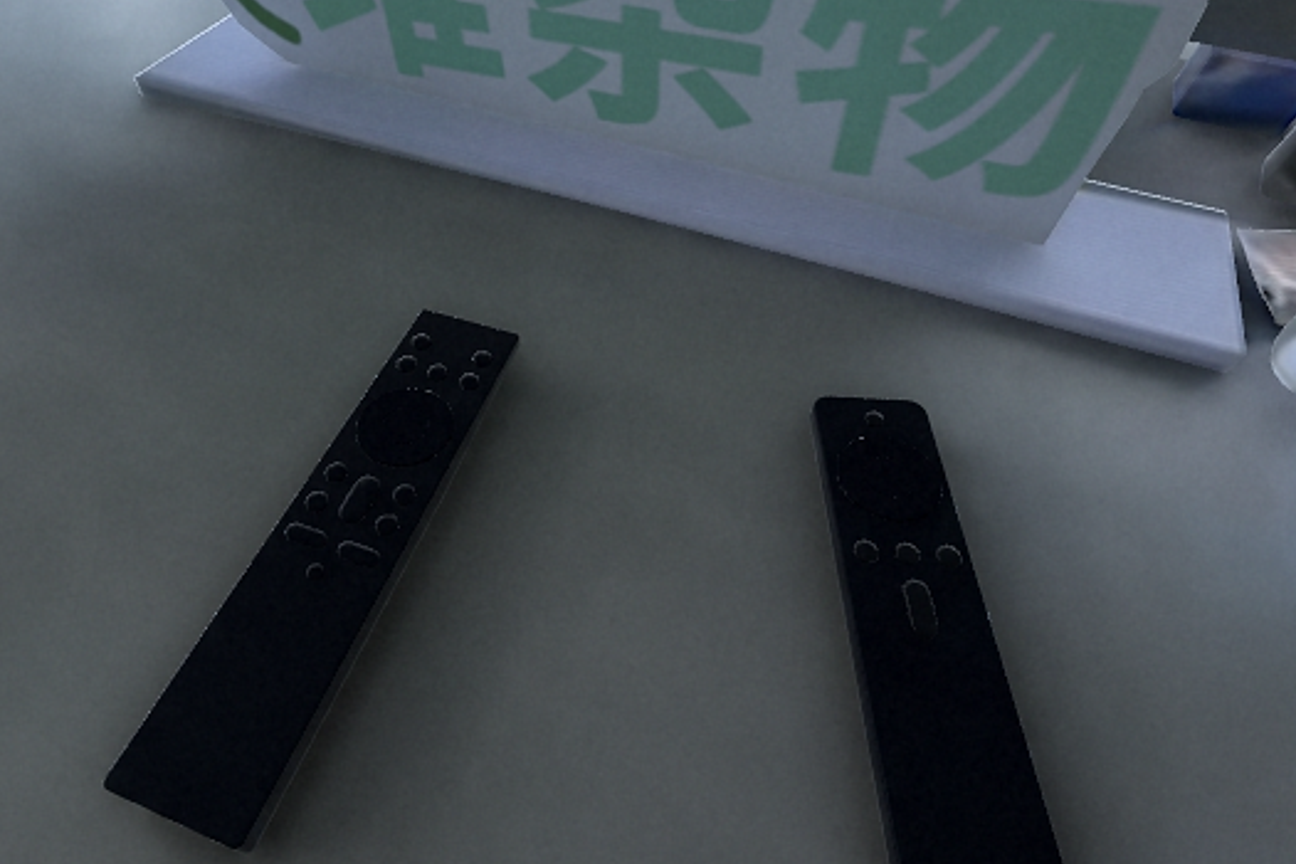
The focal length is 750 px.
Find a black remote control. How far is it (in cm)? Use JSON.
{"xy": [966, 818], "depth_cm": 17.2}
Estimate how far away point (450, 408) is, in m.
0.243
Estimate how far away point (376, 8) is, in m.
0.344
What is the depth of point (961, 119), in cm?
27.7
